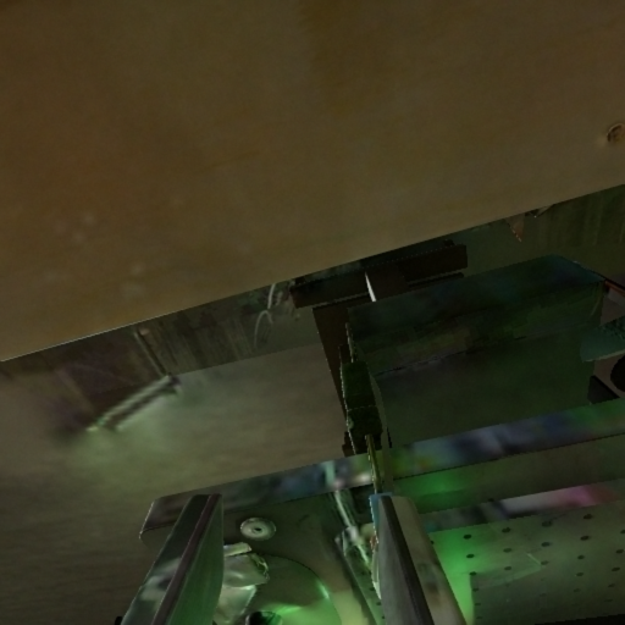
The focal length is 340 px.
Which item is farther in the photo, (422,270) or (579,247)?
(579,247)

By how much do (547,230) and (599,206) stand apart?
0.150 metres

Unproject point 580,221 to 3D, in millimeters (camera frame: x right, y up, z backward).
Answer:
(810, 275, -1040)

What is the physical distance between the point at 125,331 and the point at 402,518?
133.9 cm

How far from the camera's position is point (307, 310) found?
1181mm

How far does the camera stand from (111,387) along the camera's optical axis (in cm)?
133.8

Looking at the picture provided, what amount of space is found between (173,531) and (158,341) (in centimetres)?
129.4

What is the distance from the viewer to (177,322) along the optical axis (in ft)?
3.940

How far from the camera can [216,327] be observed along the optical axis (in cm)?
121.1

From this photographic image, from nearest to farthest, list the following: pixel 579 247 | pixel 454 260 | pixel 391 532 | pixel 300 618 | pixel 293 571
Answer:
1. pixel 391 532
2. pixel 293 571
3. pixel 300 618
4. pixel 454 260
5. pixel 579 247

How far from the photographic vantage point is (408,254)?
1.087 metres

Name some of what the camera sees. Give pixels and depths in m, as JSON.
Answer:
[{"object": "washer", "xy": [256, 523], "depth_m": 0.241}]

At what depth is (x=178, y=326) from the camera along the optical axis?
1.208m

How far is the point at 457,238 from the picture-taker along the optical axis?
41.85 inches

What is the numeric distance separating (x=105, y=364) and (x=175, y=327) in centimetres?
33.0

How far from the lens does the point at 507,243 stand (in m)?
1.071

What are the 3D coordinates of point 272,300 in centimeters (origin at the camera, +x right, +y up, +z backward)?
(-13.4, 3.9, -116.2)

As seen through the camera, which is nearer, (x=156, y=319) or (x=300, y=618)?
(x=300, y=618)
